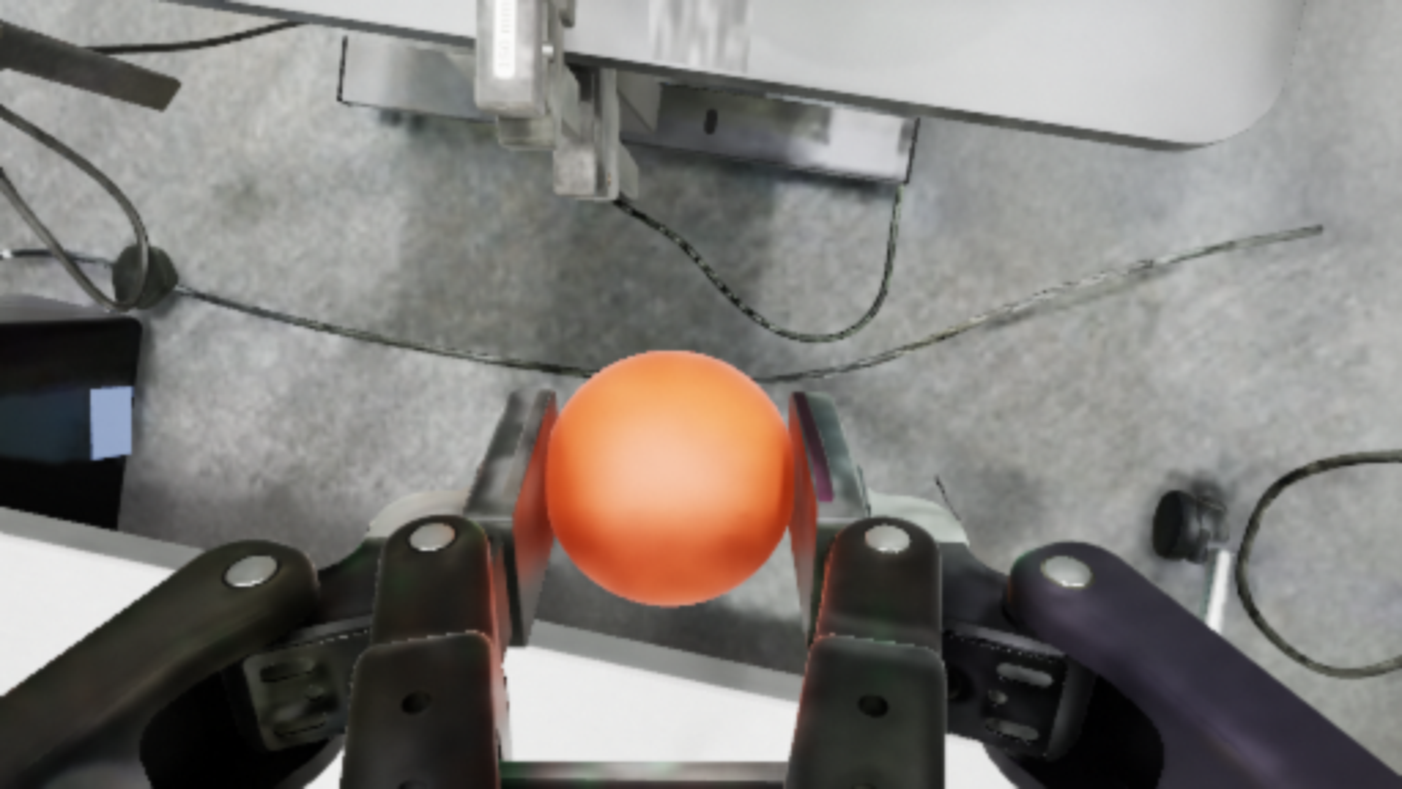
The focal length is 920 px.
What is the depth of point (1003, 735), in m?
0.10
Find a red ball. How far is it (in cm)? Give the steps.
Location: (661, 502)
Edges: (669, 350), (669, 605)
Span in pixels = 605 - 350 = 255 px
Actual span ≈ 3.8 cm
Depth = focal length × actual span / span in pixels = 920 × 3.8 / 255 = 13.7 cm
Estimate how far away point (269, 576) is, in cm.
9.8
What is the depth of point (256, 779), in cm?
10.2
